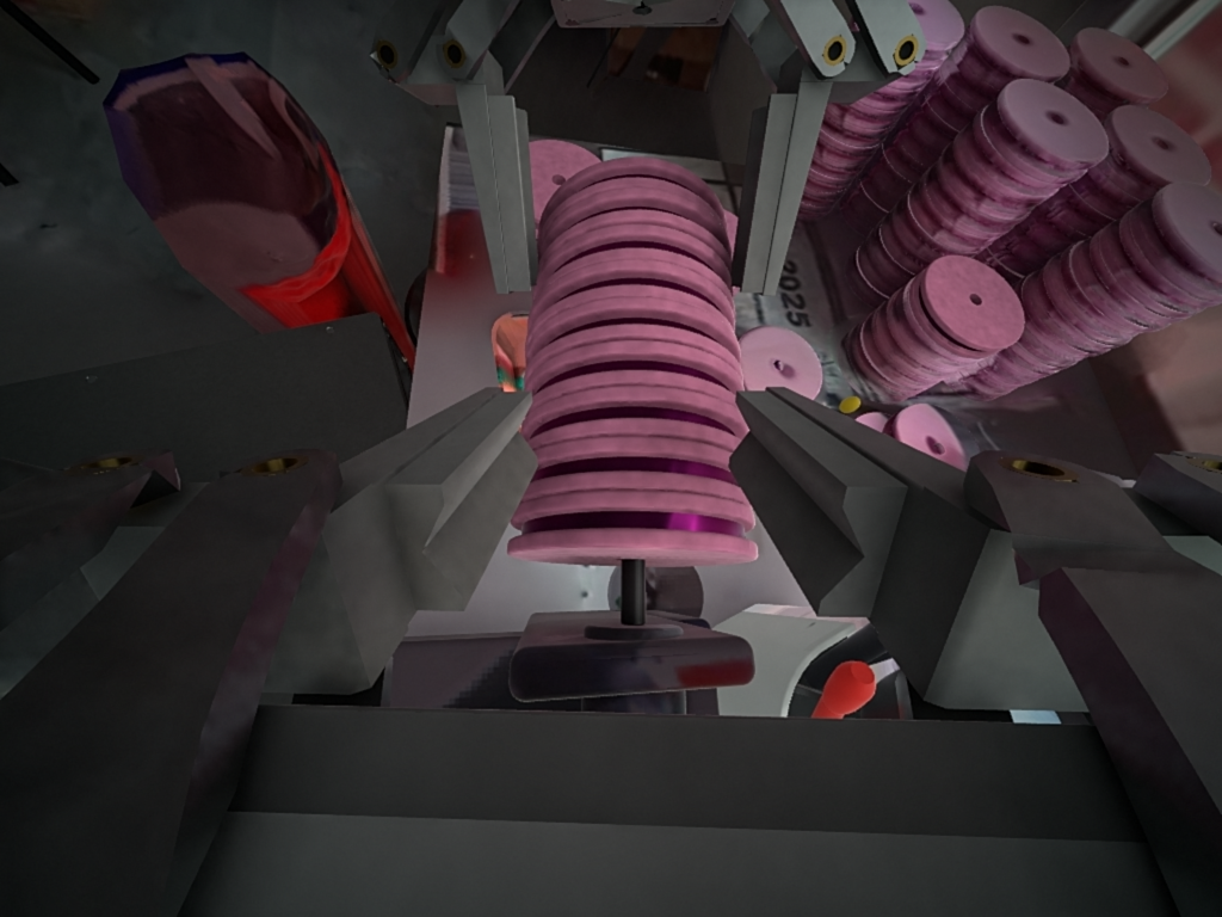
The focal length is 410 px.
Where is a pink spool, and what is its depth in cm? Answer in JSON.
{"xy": [976, 295], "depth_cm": 32.2}
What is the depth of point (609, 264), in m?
0.136
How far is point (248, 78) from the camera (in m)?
0.493
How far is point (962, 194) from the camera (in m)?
0.330
